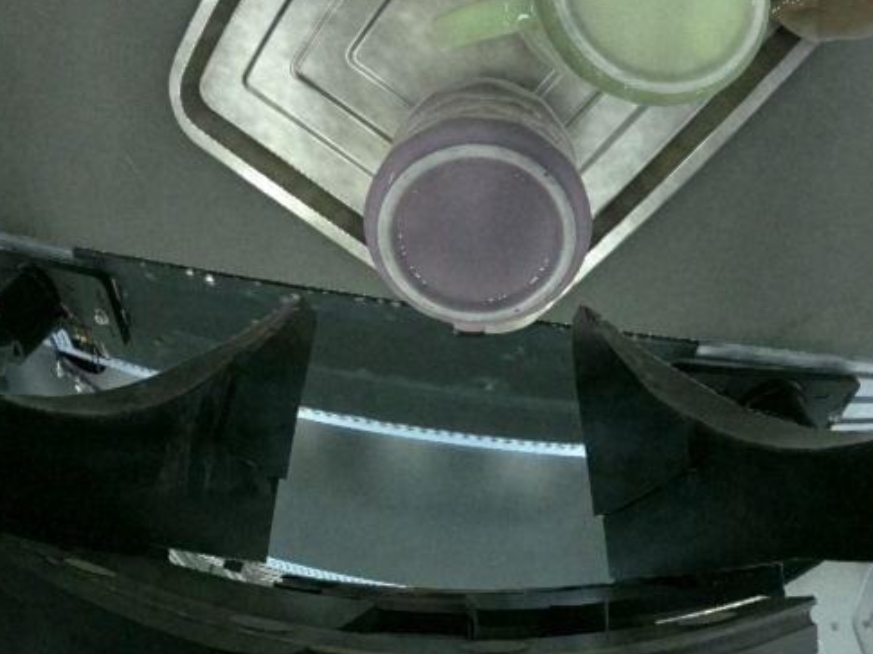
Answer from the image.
What does the purple mug @ (510, 184) measure across? Answer in a sentence. The real-world width of the purple mug @ (510, 184) is close to 0.079 m.
How far back from the lens is the purple mug @ (510, 184)? Answer in a sentence. The purple mug @ (510, 184) sits 0.151 m from the camera.
